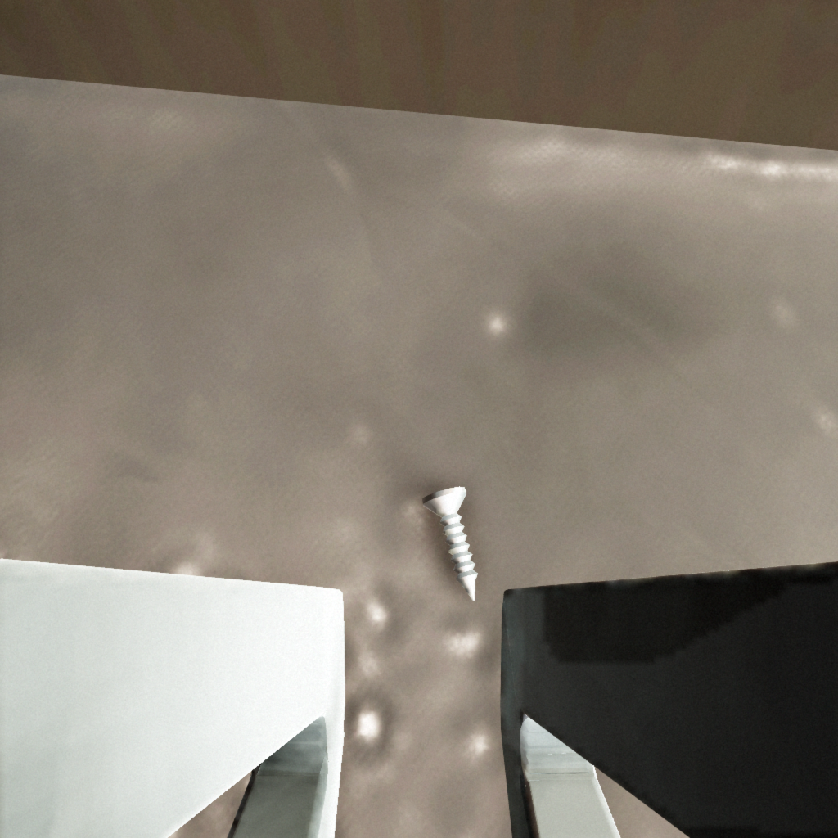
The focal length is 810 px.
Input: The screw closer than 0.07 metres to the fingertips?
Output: Yep.
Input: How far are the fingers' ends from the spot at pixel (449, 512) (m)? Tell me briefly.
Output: The Euclidean distance from the gripper fingertips to the spot at pixel (449, 512) is 0.04 metres.
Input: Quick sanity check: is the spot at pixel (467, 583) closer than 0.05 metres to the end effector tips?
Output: Yep.
